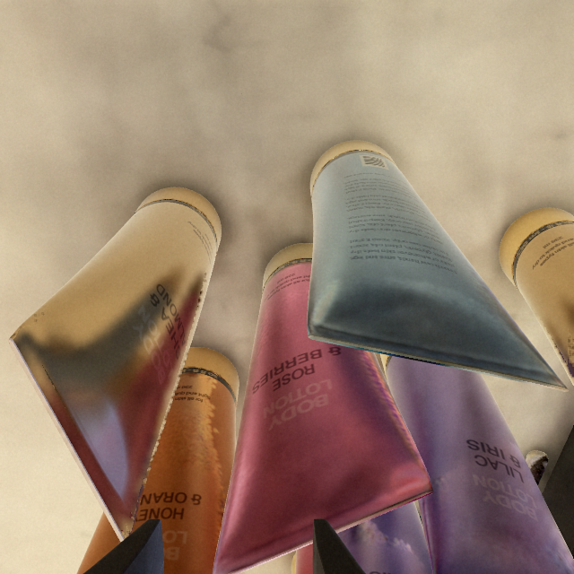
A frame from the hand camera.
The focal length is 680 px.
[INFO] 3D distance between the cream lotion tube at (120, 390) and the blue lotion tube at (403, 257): 9.8 cm.
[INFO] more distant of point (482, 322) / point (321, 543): Point (482, 322).
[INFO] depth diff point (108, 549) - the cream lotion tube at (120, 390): 6.2 cm.
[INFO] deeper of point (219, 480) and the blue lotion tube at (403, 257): Point (219, 480).
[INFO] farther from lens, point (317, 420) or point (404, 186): Point (404, 186).
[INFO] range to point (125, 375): 21.1 cm.
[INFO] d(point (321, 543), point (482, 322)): 8.8 cm.
